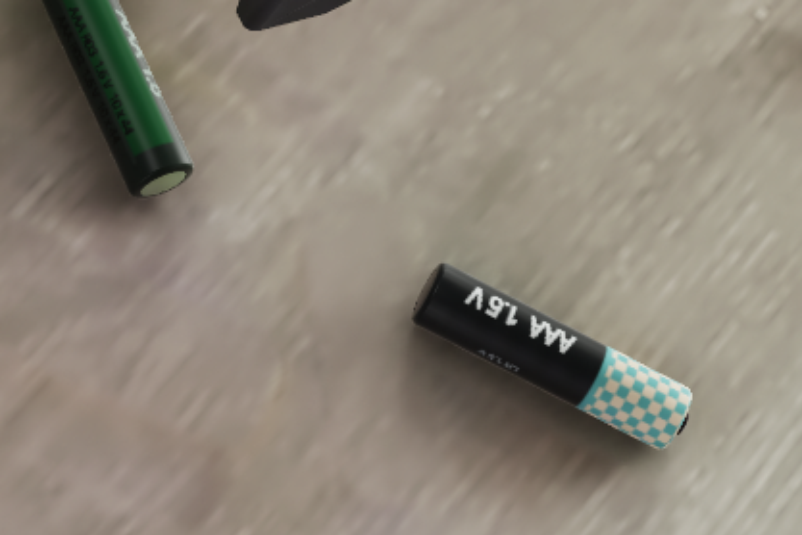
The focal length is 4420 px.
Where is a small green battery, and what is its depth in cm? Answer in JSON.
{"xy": [124, 124], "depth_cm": 64.2}
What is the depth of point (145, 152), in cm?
64.1
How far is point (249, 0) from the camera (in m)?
0.588
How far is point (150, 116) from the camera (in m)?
0.643
